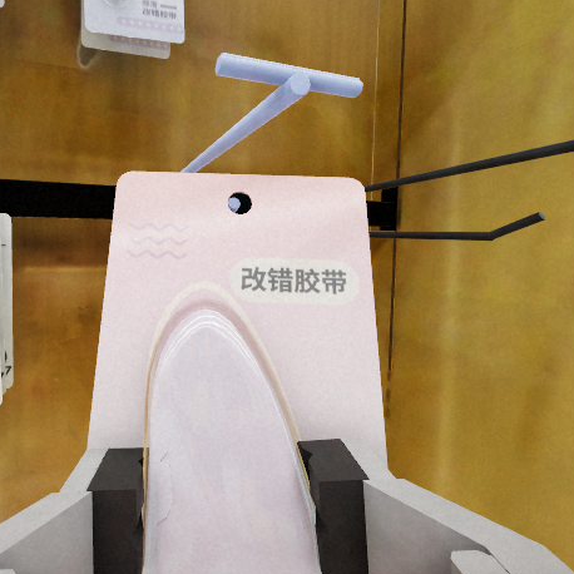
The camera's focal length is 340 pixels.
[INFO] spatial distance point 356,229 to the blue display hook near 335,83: 3.9 cm.
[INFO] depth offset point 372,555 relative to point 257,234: -2.1 cm.
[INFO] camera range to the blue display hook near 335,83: 8.2 cm.
